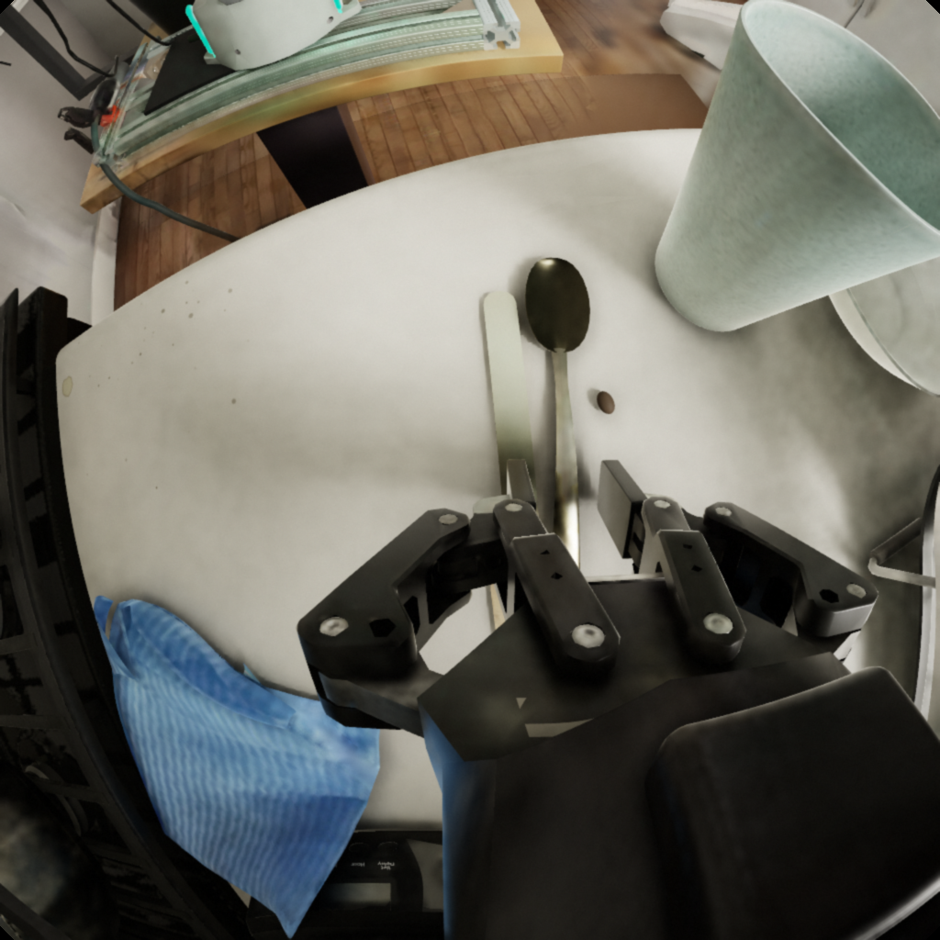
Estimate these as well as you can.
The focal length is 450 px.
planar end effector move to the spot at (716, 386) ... Right: 75 millimeters, up: 36 millimeters.
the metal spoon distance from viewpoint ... 183 millimeters.
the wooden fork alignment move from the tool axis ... Left: 18 millimeters, up: 30 millimeters.
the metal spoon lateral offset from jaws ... Right: 4 millimeters.
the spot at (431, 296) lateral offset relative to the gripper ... Left: 53 millimeters.
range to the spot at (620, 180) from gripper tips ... 158 millimeters.
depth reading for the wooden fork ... 181 millimeters.
